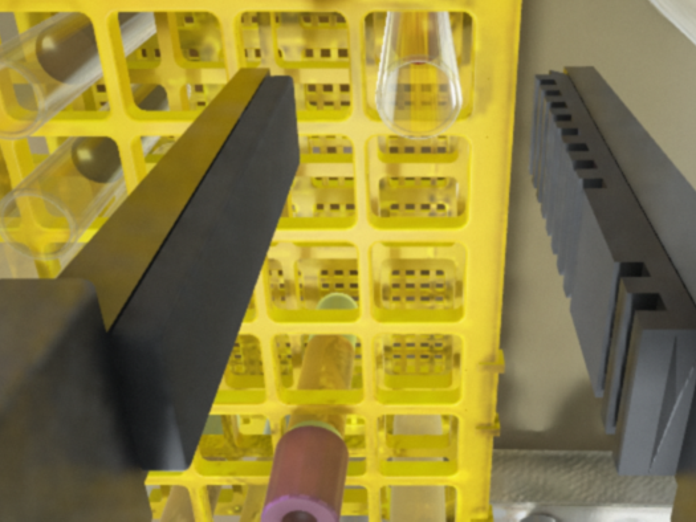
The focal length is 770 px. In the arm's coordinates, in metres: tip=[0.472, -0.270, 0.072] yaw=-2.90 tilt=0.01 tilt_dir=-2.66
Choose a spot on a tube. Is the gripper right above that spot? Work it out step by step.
Tube: pixel (418, 68)
Spot straight below the gripper: (416, 24)
Offset right in the image ≈ 0.000 m
Offset up in the image ≈ -0.007 m
Image right, in the arm's axes = (cos(yaw), sin(yaw)) = (cos(-2.90), sin(-2.90)) = (-0.971, -0.239)
Image up, in the arm's axes = (-sin(yaw), cos(yaw)) = (0.239, -0.971)
Move = offset right × image right + offset up × image up = 0.000 × (-0.971, -0.239) + (-0.007) × (0.239, -0.971) = (-0.002, 0.007) m
New position = tip + move = (0.472, -0.270) + (-0.002, 0.007) = (0.470, -0.263) m
Distance to move = √((-0.002)² + 0.007²) = 0.007 m
Lined up (within 0.02 m)? 0.007 < 0.02, so yes
